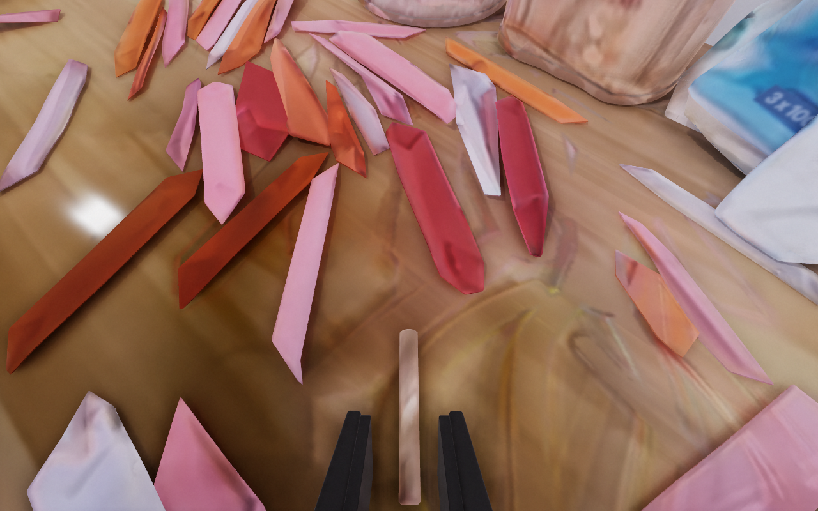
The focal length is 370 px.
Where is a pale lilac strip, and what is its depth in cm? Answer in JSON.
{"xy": [72, 73], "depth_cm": 21.8}
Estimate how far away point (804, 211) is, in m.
0.15
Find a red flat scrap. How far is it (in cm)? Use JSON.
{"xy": [261, 100], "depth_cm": 20.6}
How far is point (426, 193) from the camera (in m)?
0.17
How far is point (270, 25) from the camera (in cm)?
24.1
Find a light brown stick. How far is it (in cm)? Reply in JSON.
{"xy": [407, 367], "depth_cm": 13.2}
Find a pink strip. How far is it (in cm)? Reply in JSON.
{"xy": [321, 204], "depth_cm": 17.2}
